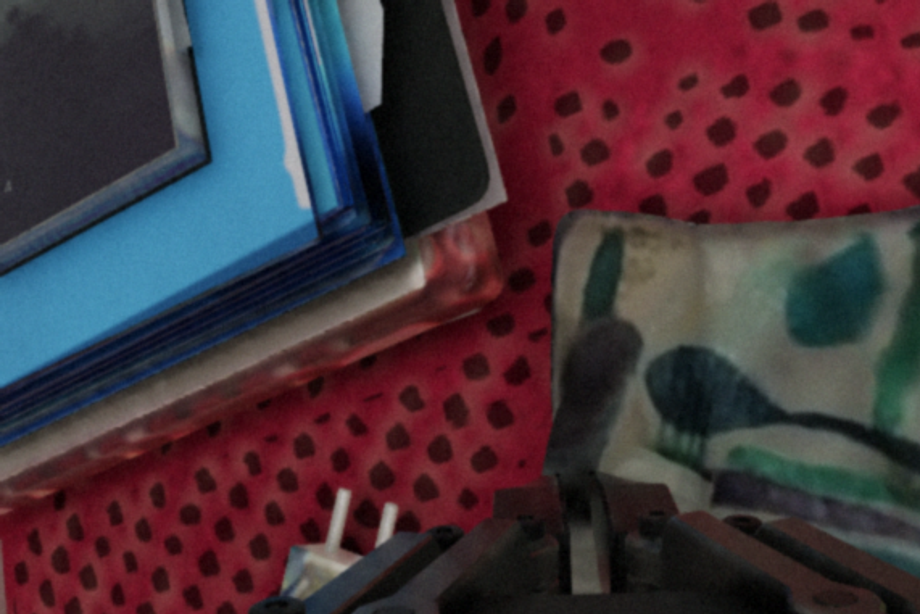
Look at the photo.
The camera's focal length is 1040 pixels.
State the up/down offset of the blue folder @ (120, 289) from the gripper's pointing line in the gripper frame. Use millimetres. Count down as positive. -> -40
how far left or right do the fingers have to go to be in line with the blue folder @ (120, 289)
Use millimetres. Count right as positive. -> -113
How far does the hand have to reach forward to get level with the blue folder @ (120, 289) in millimetres? -> 35
